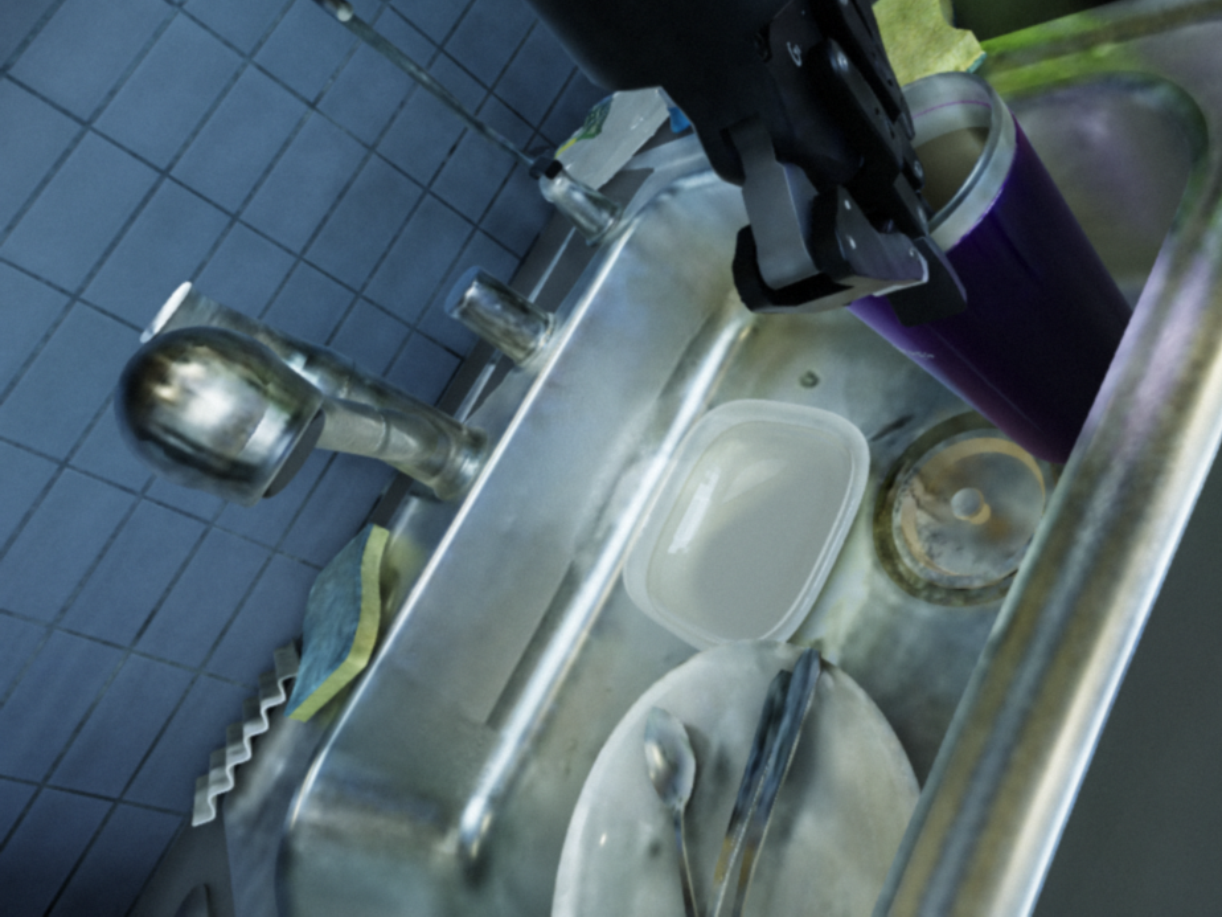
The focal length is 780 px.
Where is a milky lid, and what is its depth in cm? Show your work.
Pixel: (718, 529)
Opposite edges: (685, 641), (803, 406)
Apparent span = √((803 − 685)² + (641 − 406)²) = 263 px
Actual span ≈ 15.1 cm
Distance = focal length × actual span / apparent span = 780 × 15.1 / 263 = 44.8 cm
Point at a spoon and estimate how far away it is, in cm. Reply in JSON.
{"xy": [664, 749], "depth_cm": 41.9}
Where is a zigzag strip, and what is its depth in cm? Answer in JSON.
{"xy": [212, 786], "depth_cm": 52.7}
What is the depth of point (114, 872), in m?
0.559
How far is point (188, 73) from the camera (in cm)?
52.7
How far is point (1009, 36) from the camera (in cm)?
33.2
